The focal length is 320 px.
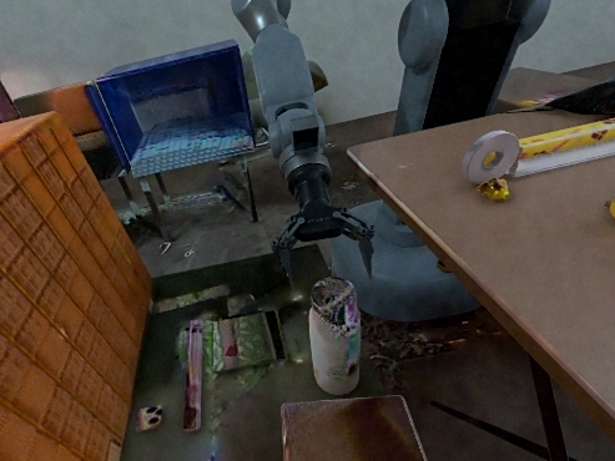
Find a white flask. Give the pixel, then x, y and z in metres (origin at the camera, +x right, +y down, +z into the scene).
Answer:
[343, 349], at (0.041, 0.163, 0.437)

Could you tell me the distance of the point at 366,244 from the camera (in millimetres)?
472

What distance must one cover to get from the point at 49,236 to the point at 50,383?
195 mm

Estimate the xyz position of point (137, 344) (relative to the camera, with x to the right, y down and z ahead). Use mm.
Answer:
(-334, 223, 554)

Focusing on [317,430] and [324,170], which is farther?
[324,170]

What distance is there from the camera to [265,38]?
2.159ft

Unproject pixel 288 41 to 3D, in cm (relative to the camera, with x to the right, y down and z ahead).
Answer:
(-5.0, -34.7, 65.1)

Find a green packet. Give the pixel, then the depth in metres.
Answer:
[230,344], 0.574 metres

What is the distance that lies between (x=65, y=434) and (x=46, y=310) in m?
0.154

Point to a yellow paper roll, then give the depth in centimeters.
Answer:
(593, 132), 57.6 centimeters

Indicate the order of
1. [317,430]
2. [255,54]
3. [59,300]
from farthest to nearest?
1. [255,54]
2. [59,300]
3. [317,430]

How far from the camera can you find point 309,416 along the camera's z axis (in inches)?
13.72

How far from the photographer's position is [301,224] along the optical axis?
486mm

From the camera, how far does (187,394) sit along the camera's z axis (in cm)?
48.4

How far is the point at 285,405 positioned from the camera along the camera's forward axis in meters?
0.359

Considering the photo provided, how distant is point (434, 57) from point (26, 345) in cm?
95.4

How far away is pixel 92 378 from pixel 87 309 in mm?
102

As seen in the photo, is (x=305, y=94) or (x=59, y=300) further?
(x=305, y=94)

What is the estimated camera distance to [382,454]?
1.047ft

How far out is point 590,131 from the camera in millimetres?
576
